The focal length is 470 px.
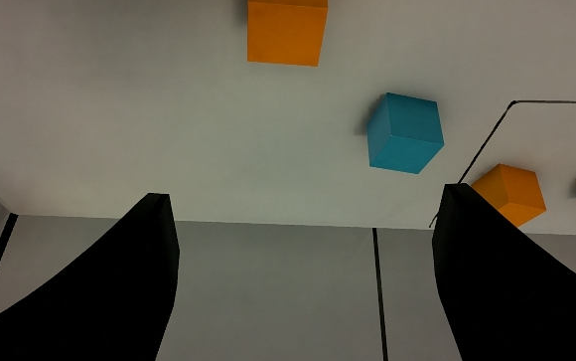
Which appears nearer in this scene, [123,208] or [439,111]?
[439,111]

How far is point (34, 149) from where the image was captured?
418 millimetres

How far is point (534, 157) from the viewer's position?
41.0cm

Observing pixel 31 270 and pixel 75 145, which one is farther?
pixel 31 270

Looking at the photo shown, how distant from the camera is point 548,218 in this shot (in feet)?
1.656

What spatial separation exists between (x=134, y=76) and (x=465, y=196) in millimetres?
282

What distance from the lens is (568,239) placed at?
0.535 m

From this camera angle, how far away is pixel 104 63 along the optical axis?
12.86 inches

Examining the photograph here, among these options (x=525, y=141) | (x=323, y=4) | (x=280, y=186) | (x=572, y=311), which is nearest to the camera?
(x=572, y=311)

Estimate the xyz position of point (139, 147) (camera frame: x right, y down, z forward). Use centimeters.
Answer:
(-12.9, -2.9, 41.2)

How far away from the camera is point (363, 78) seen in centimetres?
33.3

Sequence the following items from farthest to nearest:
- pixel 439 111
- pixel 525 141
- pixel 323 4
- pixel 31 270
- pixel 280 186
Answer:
pixel 31 270
pixel 280 186
pixel 525 141
pixel 439 111
pixel 323 4

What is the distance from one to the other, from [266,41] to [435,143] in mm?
145

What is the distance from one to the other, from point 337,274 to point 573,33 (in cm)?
30.9

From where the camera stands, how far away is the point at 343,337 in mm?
465

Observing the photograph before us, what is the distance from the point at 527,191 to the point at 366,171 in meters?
0.140

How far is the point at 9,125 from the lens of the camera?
0.390 metres

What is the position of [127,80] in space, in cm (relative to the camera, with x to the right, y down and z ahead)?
(-11.5, -7.2, 34.0)

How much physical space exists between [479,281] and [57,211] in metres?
0.512

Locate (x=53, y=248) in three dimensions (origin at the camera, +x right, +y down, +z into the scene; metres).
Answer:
(-0.252, 0.072, 0.508)

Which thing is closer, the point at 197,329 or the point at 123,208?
the point at 197,329

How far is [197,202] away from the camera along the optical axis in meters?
0.493
